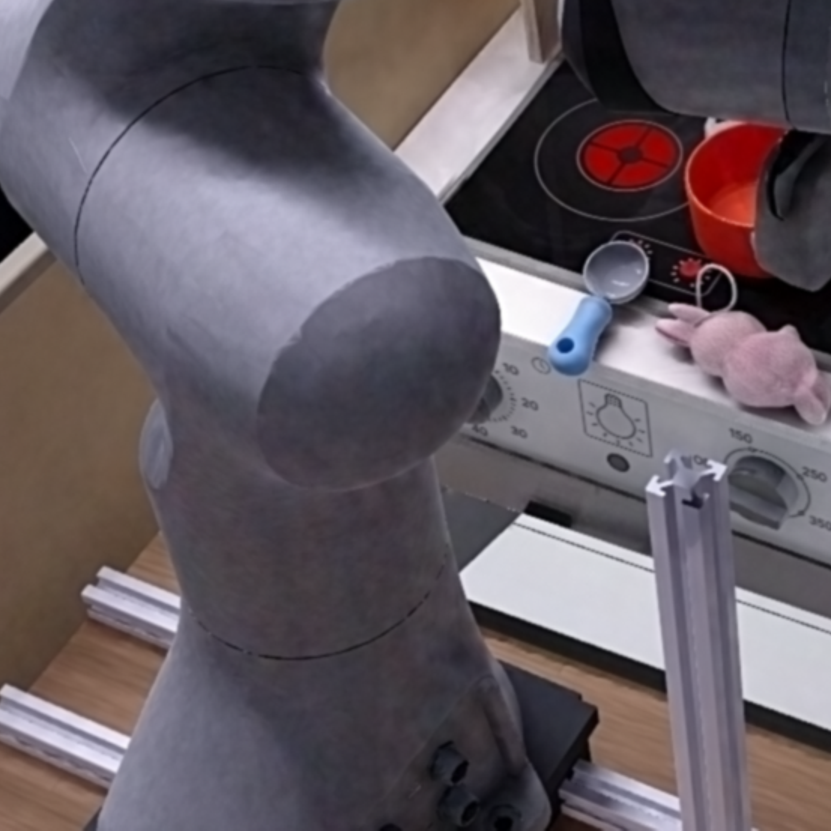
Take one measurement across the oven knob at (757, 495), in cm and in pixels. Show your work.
Physical size ≈ 3.3 cm
Edges: (746, 518), (774, 462)
Size in pixels = sqrt((774 - 746)^2 + (518 - 462)^2) = 63 px
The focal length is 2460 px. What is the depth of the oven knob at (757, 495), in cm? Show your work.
Distance = focal length * physical size / size in pixels = 2460 * 3.3 / 63 = 128.9 cm
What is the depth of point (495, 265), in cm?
133.9
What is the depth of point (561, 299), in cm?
131.8
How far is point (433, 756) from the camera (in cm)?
101.5
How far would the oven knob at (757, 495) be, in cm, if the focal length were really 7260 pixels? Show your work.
Distance = focal length * physical size / size in pixels = 7260 * 3.3 / 63 = 380.3 cm
